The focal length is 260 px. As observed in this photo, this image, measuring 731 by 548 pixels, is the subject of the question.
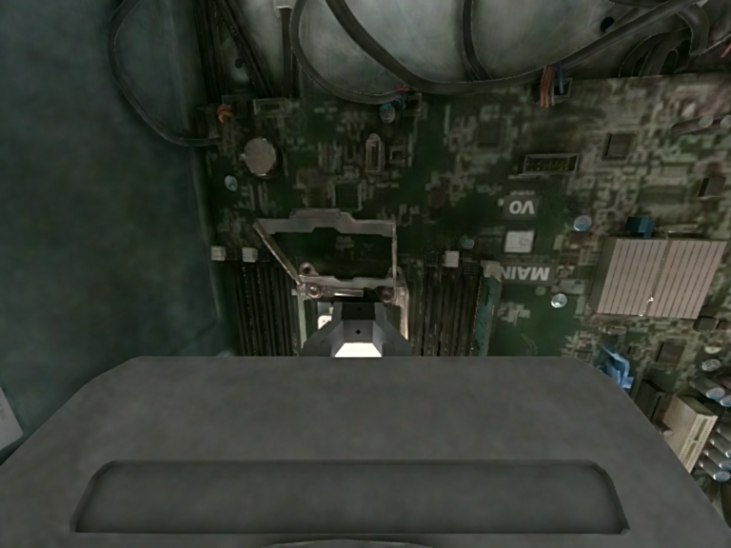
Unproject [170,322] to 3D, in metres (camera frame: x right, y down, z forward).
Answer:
(-0.107, 0.026, 0.141)

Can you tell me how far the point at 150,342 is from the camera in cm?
13.1

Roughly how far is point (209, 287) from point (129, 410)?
0.09 m

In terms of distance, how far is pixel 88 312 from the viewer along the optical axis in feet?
0.34

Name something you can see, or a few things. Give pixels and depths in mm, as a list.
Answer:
- green ram stick (479, 342): 142 mm

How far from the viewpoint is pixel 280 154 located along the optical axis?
146mm

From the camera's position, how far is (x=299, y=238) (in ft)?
0.53

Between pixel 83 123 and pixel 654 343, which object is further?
pixel 654 343

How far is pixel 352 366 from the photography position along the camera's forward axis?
0.332ft

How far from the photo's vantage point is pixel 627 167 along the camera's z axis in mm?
124

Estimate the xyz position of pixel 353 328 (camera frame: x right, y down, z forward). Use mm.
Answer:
(-6, 30, 140)

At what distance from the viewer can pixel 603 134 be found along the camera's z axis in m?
0.12

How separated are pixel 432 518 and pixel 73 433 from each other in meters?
0.11

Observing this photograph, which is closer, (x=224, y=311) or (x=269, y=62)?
(x=269, y=62)

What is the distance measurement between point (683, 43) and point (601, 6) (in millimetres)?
38

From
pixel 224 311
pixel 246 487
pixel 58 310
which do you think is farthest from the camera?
pixel 224 311

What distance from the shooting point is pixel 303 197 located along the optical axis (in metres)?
0.15

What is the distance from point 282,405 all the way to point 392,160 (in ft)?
0.40
